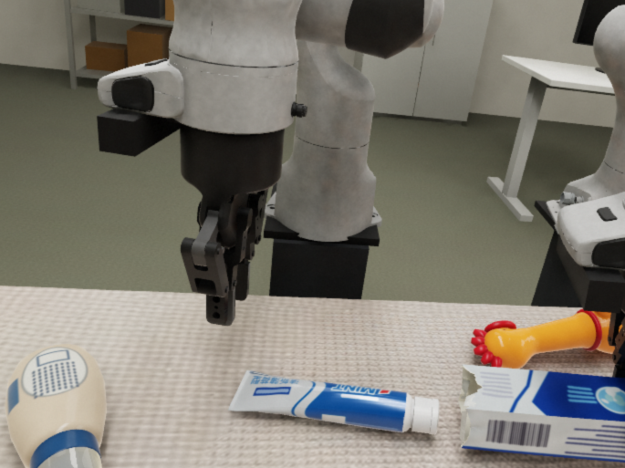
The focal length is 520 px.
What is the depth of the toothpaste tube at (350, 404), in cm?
47.9
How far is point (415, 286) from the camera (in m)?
1.997
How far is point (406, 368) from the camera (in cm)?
55.7
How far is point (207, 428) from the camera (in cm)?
45.3
